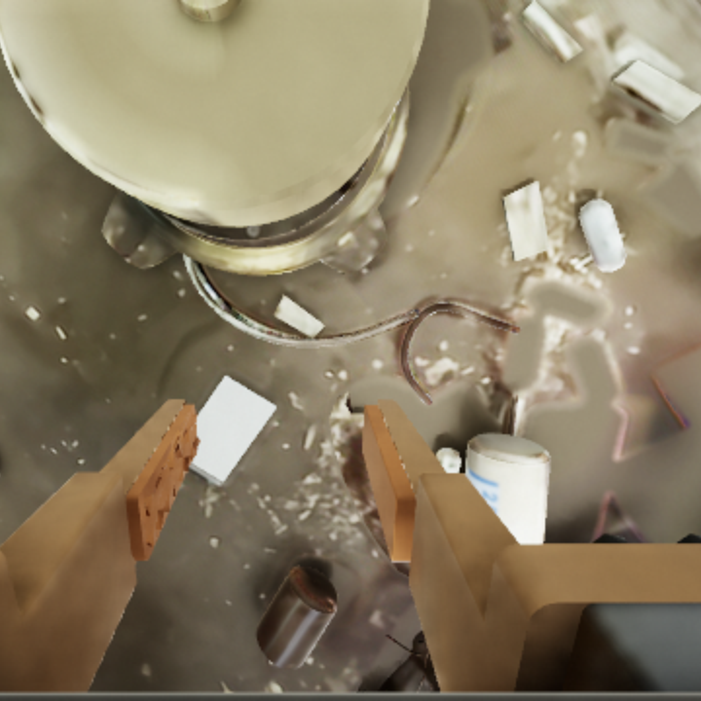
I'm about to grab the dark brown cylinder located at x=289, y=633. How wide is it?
Looks like 0.9 inches.
